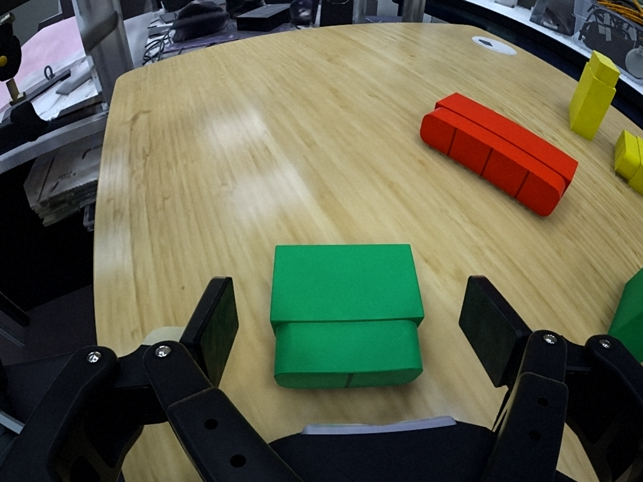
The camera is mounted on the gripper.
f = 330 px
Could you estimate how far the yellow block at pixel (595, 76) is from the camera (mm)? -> I'd say 239 millimeters.
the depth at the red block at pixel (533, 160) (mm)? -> That's 199 millimeters.
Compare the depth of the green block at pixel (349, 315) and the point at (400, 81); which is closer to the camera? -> The green block at pixel (349, 315) is the nearer one.
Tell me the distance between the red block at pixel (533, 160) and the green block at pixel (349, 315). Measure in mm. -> 185 millimeters
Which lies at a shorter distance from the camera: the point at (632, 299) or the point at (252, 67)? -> That's the point at (632, 299).
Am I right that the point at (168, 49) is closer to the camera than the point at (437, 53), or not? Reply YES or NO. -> NO
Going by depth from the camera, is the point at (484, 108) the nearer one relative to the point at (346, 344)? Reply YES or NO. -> NO
